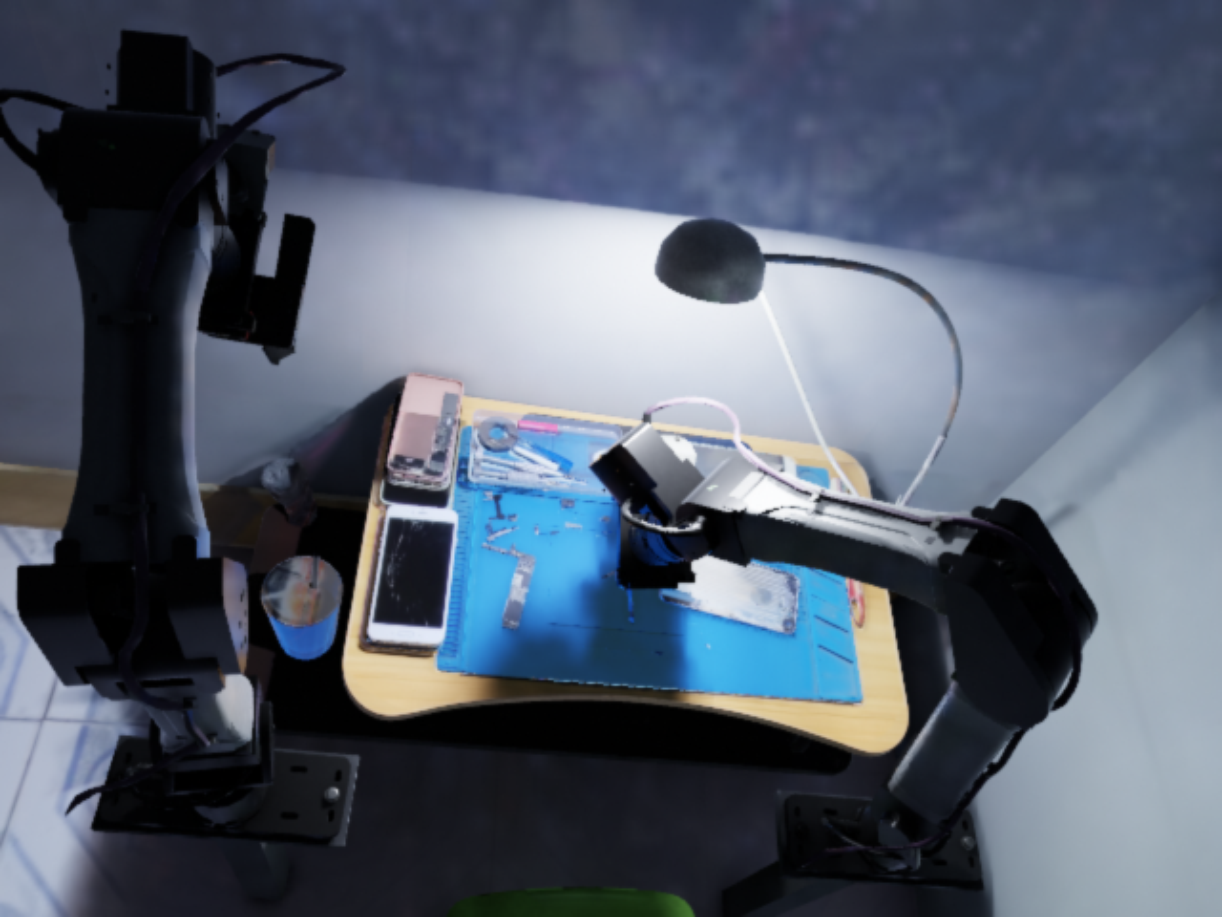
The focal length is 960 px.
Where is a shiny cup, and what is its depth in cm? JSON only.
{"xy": [294, 618], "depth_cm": 109.1}
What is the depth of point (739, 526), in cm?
75.3
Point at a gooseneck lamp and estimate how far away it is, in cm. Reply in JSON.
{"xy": [692, 268], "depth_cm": 73.9}
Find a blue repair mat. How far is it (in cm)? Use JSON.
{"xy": [573, 627], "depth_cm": 100.7}
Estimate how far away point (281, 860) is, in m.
1.130
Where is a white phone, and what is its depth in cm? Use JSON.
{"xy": [403, 562], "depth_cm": 99.0}
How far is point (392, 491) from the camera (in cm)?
103.9
